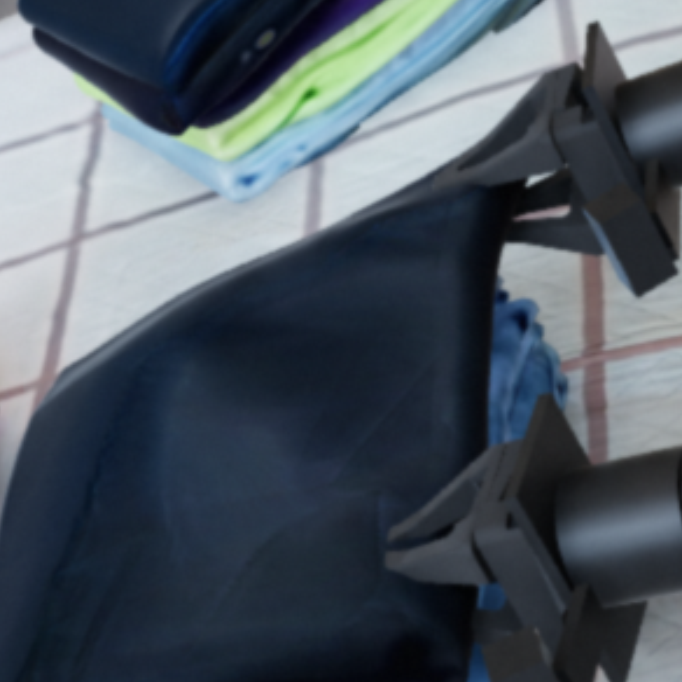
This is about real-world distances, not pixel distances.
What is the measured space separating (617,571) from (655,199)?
0.731 ft

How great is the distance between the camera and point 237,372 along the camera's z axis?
1306mm

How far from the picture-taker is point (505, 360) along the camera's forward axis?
1.360 meters

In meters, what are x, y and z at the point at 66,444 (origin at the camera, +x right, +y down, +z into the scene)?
(-0.130, 0.049, 1.322)

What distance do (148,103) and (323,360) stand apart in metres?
0.452

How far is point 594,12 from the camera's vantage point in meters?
1.754

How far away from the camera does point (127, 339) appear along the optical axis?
1370 mm

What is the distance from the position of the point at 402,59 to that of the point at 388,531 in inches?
25.86

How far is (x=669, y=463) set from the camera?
1.094 meters

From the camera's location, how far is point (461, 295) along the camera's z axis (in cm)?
127.8

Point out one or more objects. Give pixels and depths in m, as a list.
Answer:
- black sweater (267, 545): 1.210 m
- lime shirt (328, 71): 1.754 m

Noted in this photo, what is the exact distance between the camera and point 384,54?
175.9 centimetres

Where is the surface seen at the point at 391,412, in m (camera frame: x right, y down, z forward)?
(0.022, 0.032, 1.242)

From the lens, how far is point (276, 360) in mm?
1299

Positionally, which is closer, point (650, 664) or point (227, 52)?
point (650, 664)

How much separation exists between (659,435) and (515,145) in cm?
16.3
